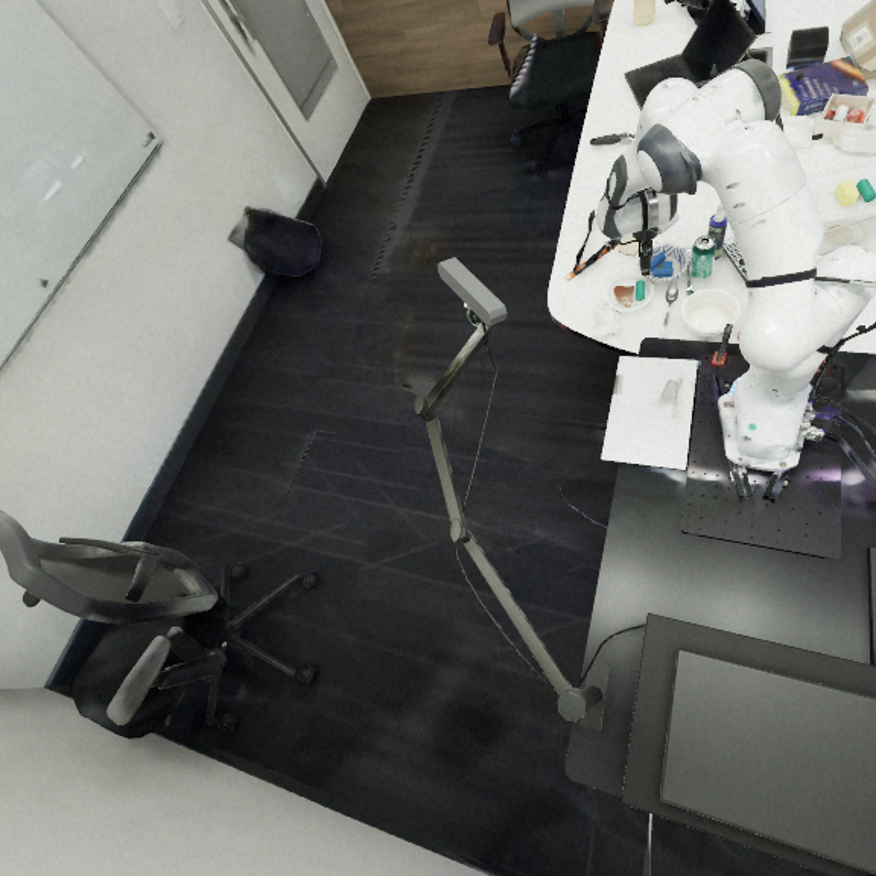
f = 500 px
The vector from the white rectangular sheet located at column 654, row 405 to the dark grey panel located at column 776, row 738 has a length of 70.3 centimetres.
The width of the white rectangular sheet located at column 654, row 405 is about 19.0 centimetres.
In this photo, of the white rectangular sheet located at column 654, row 405 and the dark grey panel, the more distant one is the white rectangular sheet.
